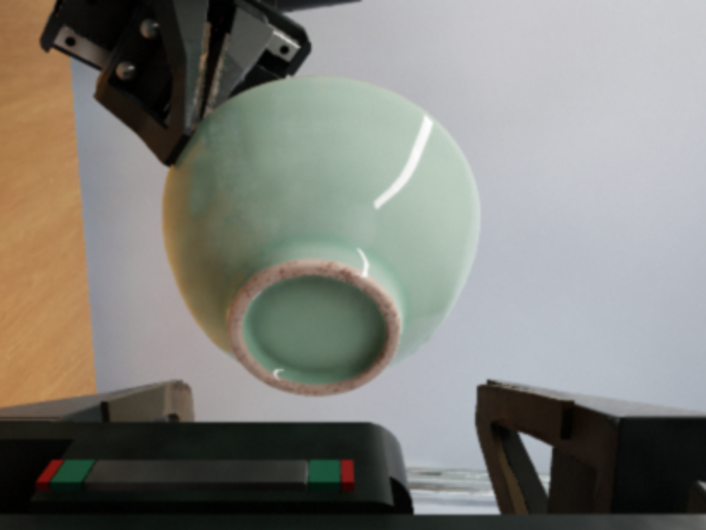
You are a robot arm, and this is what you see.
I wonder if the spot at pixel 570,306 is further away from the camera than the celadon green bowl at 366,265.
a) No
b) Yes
b
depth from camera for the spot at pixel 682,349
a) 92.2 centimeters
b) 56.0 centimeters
a
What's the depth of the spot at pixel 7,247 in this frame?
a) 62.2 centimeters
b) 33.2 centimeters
a
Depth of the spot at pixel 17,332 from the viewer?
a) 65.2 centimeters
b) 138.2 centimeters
a
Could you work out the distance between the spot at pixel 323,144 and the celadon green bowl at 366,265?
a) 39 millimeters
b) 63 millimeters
a
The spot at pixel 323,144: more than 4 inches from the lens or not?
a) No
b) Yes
b
